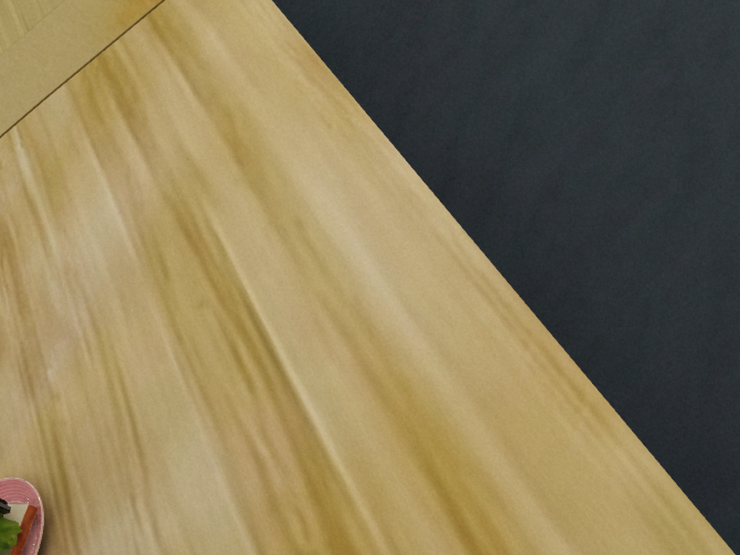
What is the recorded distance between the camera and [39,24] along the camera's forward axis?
80.29 inches

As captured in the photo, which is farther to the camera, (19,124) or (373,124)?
(19,124)

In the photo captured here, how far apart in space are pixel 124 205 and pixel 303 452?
2.086 feet

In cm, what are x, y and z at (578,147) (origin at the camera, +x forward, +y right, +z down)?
(208.9, 47.5, -29.6)

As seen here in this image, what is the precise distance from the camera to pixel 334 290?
1.209m

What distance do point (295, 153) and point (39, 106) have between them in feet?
2.406

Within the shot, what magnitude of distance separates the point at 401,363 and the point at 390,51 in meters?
1.666

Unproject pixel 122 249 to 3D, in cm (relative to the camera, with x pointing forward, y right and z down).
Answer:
(147.8, -39.3, -4.4)

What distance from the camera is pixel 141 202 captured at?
1.518m

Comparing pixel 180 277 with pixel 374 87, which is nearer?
pixel 180 277

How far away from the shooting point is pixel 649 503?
872 mm

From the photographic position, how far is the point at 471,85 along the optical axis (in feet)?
7.748

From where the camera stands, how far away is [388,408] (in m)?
1.074

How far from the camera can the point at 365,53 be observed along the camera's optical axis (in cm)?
264.1

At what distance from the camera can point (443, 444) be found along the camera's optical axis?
3.328 ft

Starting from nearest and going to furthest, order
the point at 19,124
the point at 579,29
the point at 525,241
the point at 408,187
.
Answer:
the point at 408,187 < the point at 19,124 < the point at 525,241 < the point at 579,29

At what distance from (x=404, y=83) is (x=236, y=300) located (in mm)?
1356

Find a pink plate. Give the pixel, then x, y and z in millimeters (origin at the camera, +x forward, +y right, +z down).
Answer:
(23, 493), at (1290, -478, 298)
